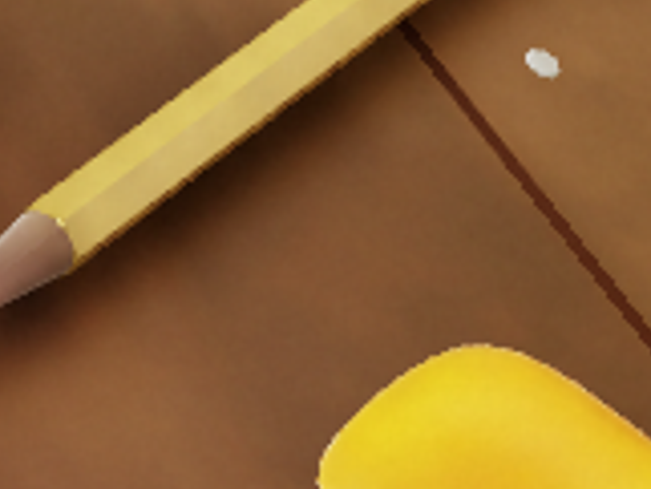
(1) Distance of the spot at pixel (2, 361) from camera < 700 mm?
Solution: yes
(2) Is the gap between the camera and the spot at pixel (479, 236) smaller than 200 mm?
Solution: no
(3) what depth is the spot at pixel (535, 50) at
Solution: approx. 440 mm
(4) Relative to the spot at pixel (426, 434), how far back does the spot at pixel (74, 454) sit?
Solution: approx. 101 mm
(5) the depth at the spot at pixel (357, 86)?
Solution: approx. 436 mm
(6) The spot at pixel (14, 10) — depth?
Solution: approx. 449 mm
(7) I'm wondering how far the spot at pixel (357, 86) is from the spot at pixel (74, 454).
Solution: approx. 61 mm
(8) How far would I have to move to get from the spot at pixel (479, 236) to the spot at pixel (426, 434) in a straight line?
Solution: approx. 126 mm
